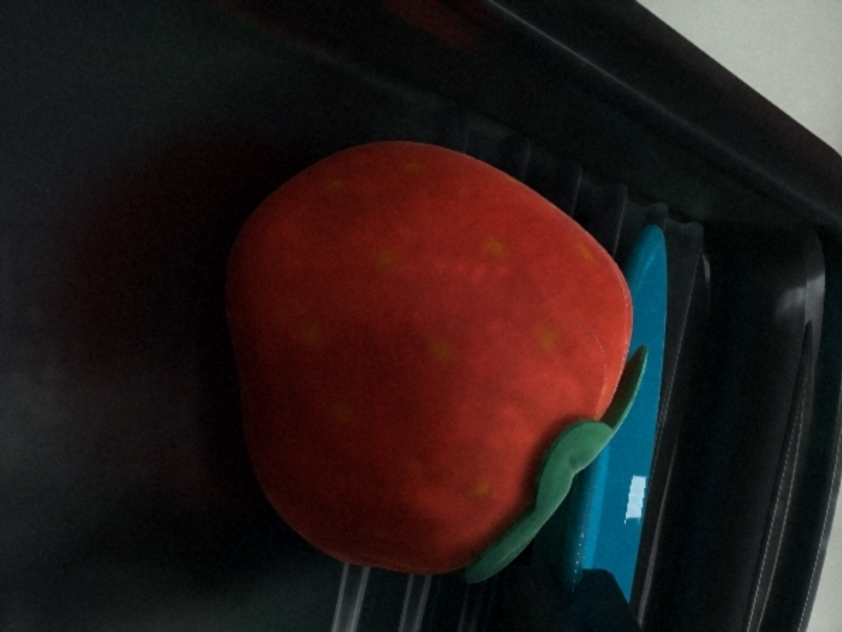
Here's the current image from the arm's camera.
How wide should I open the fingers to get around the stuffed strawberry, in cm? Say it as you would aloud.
five centimetres
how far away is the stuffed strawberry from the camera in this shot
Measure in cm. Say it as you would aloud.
fourteen centimetres
